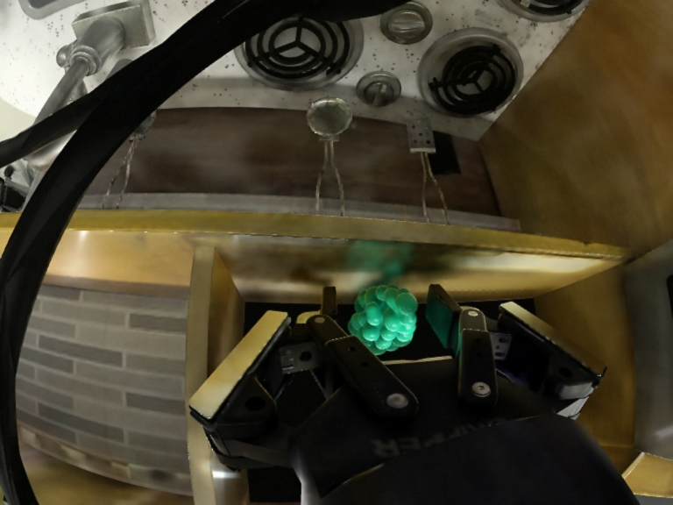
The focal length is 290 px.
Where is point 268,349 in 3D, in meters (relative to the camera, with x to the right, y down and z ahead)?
(-0.024, 0.034, 0.098)

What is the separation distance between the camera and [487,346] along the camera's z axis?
3.53 inches

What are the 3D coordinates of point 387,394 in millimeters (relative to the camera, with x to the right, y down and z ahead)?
(14, 39, 72)

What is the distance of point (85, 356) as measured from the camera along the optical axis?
0.172 m

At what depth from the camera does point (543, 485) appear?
0.078 ft

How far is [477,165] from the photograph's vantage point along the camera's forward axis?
0.367 meters

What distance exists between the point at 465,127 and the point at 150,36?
409 mm

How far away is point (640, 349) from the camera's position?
129 millimetres

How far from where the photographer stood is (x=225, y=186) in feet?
0.916

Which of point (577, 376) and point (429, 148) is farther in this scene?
point (429, 148)

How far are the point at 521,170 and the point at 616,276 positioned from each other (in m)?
0.177

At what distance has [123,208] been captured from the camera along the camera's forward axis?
22.4 cm

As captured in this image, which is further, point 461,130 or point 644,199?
point 461,130

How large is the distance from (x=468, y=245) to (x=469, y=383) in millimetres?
63

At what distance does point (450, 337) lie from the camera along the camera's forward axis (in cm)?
13.3

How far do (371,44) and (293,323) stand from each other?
0.923 ft

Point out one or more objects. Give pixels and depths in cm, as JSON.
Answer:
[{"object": "hanging perforated utensil", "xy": [425, 150], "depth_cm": 27.0}, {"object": "hob knob", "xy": [402, 24], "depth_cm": 21.0}, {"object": "green grape toy", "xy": [379, 316], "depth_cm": 15.5}]
